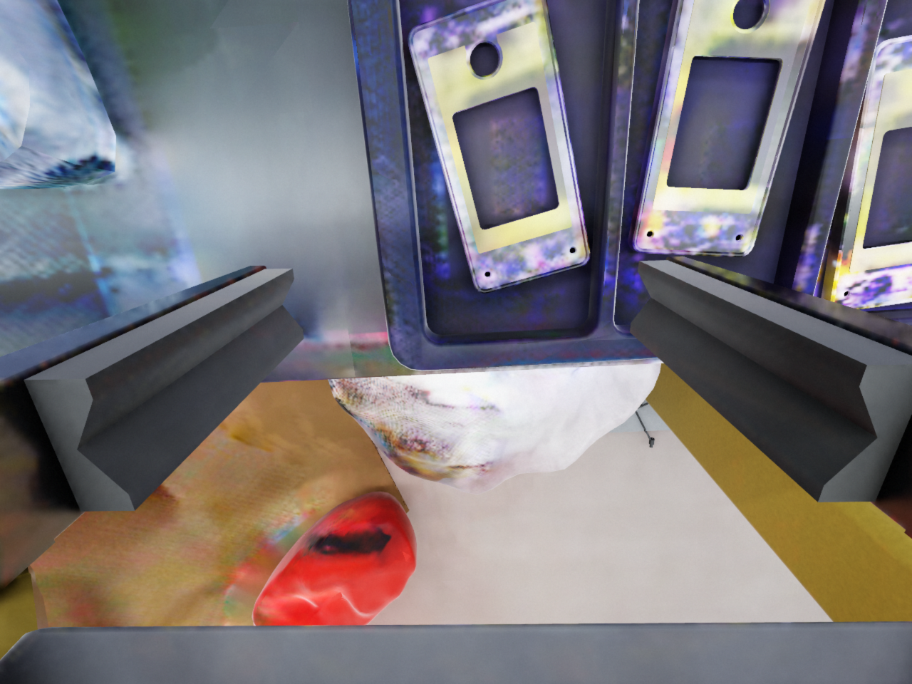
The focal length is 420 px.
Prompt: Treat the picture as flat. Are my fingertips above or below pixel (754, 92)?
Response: below

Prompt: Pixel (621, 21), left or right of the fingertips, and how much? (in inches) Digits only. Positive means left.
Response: -2.1

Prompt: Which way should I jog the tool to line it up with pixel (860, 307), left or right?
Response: right

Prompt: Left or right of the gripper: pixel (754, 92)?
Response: right

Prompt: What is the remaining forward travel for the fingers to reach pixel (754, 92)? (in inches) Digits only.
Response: 2.3

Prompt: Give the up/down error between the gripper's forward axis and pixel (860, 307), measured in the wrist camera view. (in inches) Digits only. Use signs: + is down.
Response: 0.9

